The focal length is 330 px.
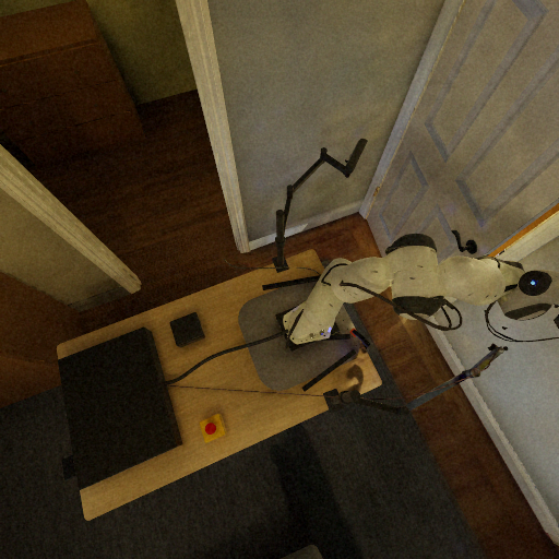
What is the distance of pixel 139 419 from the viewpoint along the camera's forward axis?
3.967 feet

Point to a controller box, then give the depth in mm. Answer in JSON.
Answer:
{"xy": [111, 373], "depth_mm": 1270}

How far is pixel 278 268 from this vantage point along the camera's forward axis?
1.464 meters

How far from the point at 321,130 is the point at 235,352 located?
1.155 metres

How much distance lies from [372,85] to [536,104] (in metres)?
0.702

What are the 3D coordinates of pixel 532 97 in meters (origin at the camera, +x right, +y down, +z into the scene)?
(0.805, -0.579, 1.040)

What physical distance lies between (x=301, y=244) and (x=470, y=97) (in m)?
1.409

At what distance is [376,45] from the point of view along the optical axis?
1.326 m

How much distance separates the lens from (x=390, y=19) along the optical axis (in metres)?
1.249

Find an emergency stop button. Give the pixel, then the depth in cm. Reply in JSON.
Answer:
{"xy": [212, 424], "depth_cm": 120.7}

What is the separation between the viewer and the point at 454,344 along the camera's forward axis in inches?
79.78

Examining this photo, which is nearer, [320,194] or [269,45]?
[269,45]

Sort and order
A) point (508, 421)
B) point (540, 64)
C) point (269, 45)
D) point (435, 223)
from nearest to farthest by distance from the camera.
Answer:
point (540, 64)
point (269, 45)
point (435, 223)
point (508, 421)

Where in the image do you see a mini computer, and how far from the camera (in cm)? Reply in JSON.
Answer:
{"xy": [180, 326], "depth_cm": 138.0}

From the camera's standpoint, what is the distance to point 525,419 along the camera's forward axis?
5.488 ft

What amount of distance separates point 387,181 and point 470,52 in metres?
0.892

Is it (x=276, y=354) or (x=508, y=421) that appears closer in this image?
(x=276, y=354)

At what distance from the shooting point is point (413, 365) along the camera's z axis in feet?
7.062

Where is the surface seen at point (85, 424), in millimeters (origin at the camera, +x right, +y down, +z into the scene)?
(-714, 533, 1202)

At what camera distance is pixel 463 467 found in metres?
1.931
